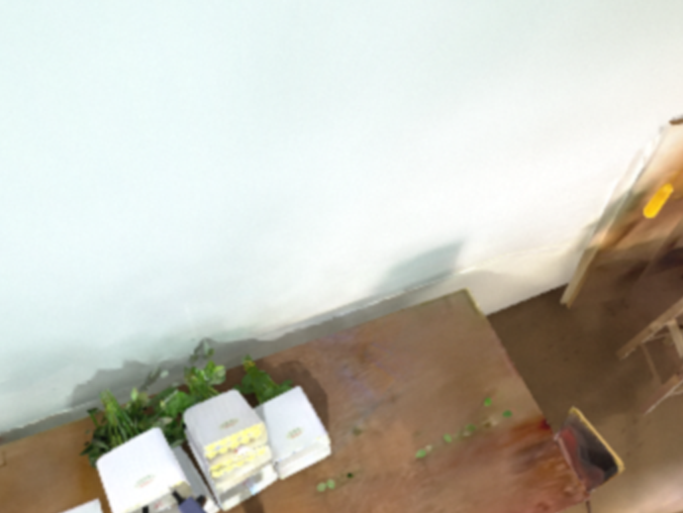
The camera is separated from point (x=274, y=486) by 2.22 metres.
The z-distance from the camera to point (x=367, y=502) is 2.21 metres.
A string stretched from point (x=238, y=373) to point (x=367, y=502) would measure 0.65 metres.
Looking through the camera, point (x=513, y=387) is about 2.47 metres away.
